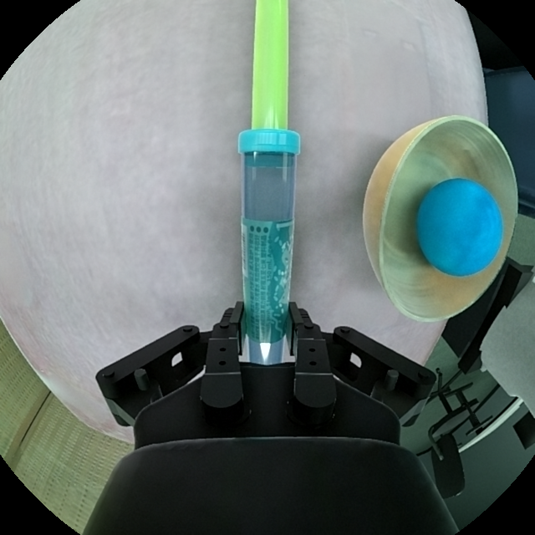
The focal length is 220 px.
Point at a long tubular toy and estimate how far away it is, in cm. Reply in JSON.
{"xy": [263, 187], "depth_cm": 9.7}
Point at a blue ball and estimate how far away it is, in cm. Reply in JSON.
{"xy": [457, 244], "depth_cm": 8.8}
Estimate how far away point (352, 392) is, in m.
0.064
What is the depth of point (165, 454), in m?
0.022
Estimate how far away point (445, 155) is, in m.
0.101
